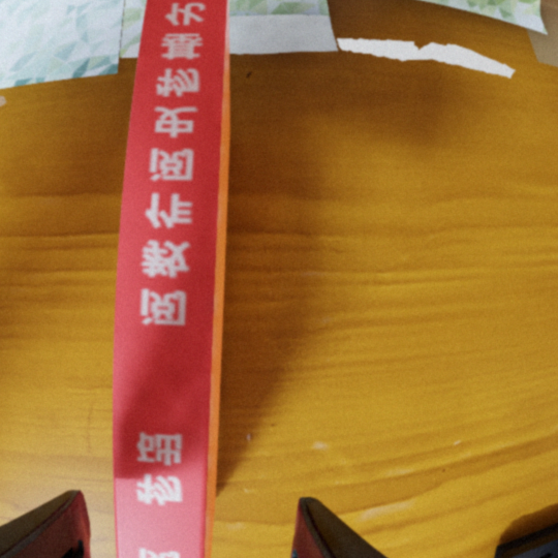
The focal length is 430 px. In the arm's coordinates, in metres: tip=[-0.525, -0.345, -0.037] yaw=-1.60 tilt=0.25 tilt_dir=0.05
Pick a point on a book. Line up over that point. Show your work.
Book: at (159, 493)
Going straight down, the gripper lands at: (191, 493)
Error right in the image ≈ -0.008 m
Error up in the image ≈ 0.000 m
Image right, in the arm's axes = (cos(yaw), sin(yaw)) = (cos(-1.60), sin(-1.60)) = (-0.029, -1.000)
Image up, in the arm's axes = (-sin(yaw), cos(yaw)) = (1.000, -0.029)
Move = error right × image right + error up × image up = -0.008 × (-0.029, -1.000) + 0.000 × (1.000, -0.029) = (0.000, 0.008) m
Goal = tip + move = (-0.525, -0.345) + (0.000, 0.008) = (-0.525, -0.337) m
Length of the move = √(0.000² + 0.008²) = 0.008 m
Lined up already (within 0.02 m)? 0.008 < 0.02, so yes
